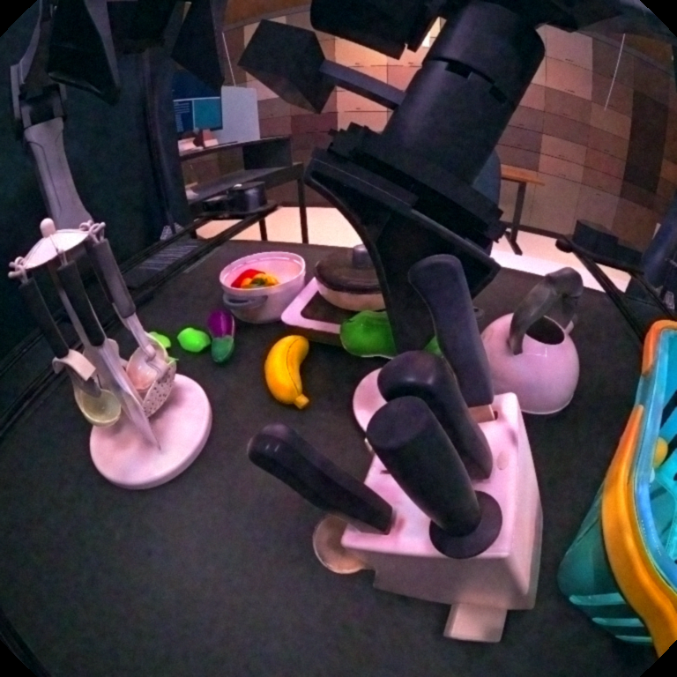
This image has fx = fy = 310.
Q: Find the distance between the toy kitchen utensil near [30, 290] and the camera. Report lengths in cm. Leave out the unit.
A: 12.3
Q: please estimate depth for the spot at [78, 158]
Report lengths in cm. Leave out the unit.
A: 40.6
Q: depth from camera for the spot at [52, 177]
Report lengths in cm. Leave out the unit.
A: 26.1
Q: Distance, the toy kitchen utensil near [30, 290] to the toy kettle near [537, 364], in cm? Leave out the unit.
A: 38.7
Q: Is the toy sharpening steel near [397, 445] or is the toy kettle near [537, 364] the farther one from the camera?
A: toy kettle
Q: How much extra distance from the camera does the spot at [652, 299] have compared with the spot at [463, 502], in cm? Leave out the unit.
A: 37.9
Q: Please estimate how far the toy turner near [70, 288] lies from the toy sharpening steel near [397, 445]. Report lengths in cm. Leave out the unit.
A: 19.7
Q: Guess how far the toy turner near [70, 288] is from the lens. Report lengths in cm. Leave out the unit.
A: 13.7
